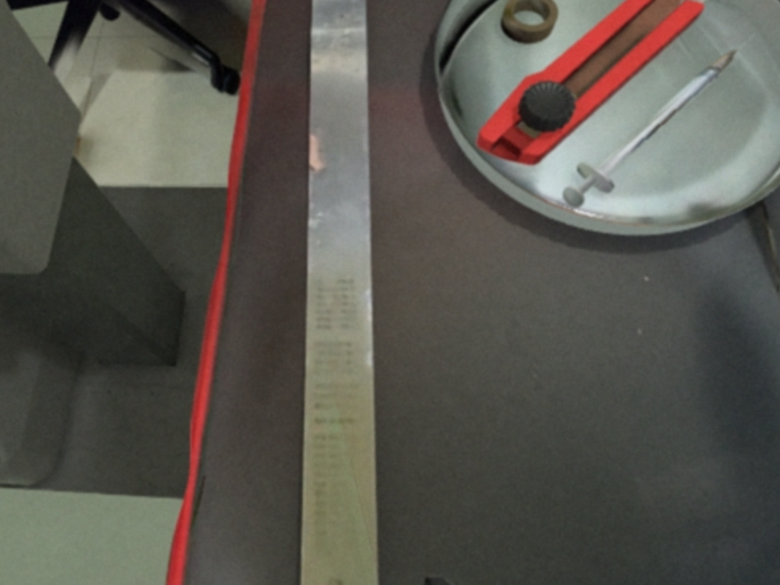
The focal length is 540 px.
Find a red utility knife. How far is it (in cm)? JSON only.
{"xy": [550, 111], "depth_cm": 21.8}
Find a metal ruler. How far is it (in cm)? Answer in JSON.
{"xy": [352, 516], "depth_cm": 19.1}
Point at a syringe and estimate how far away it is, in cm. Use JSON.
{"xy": [601, 170], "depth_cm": 21.9}
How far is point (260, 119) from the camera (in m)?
0.253
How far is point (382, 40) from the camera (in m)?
0.262
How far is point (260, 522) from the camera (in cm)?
19.7
